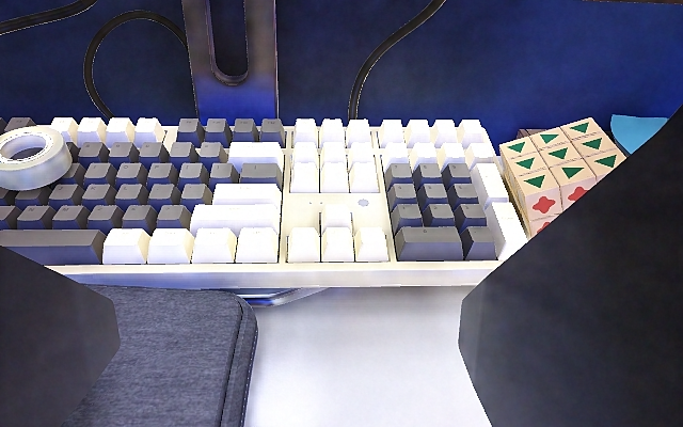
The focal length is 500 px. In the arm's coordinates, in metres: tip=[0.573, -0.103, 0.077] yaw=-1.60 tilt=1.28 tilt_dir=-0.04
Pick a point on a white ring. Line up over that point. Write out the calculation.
White ring: pixel (18, 168)
Going straight down, the gripper lands: below the image
Offset right in the image: about -0.170 m
Offset up in the image: about 0.170 m
Image right, in the arm's axes = (cos(yaw), sin(yaw)) = (cos(-1.60), sin(-1.60)) = (-0.029, -1.000)
Image up, in the arm's axes = (-sin(yaw), cos(yaw)) = (1.000, -0.029)
Move = offset right * image right + offset up * image up = -0.170 * (-0.029, -1.000) + 0.170 * (1.000, -0.029) = (0.175, 0.165) m
Goal = tip + move = (0.573, -0.103) + (0.175, 0.165) = (0.748, 0.062) m
Length of the move = sqrt(0.175^2 + 0.165^2) = 0.241 m
Lined up to begin with (within 0.02 m)? 0.241 >= 0.02, so no
